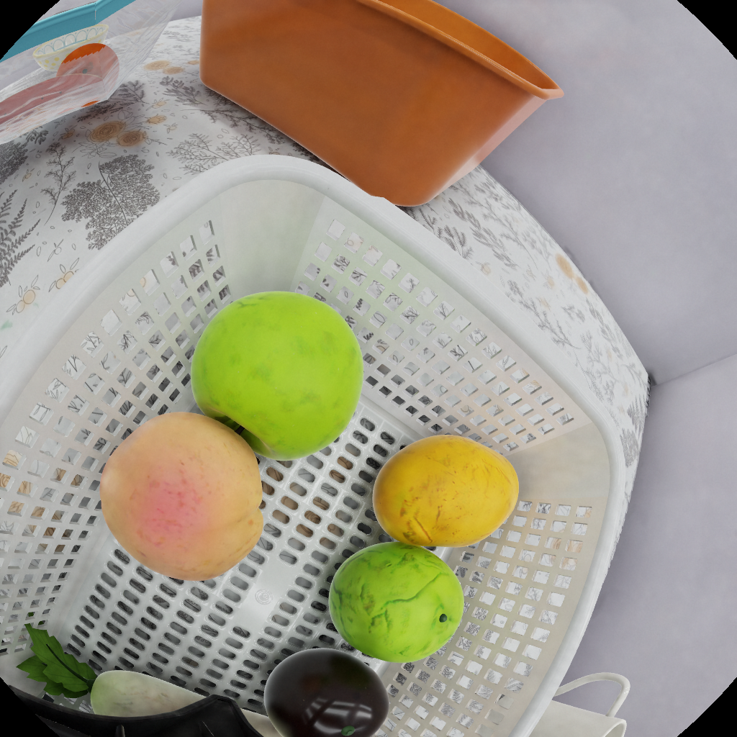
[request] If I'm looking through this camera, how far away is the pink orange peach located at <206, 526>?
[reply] 9.4 cm.
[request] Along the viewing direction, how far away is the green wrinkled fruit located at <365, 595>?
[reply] 12.3 cm.
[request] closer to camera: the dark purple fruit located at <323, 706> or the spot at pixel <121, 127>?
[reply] The dark purple fruit located at <323, 706>.
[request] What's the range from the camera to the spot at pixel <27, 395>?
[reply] 6.5 cm.
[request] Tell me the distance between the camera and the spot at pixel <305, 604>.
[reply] 15.6 cm.
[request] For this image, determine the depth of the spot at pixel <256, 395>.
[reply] 11.3 cm.
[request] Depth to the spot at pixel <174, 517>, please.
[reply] 8.8 cm.
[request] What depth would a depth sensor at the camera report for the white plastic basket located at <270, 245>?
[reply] 14.9 cm.
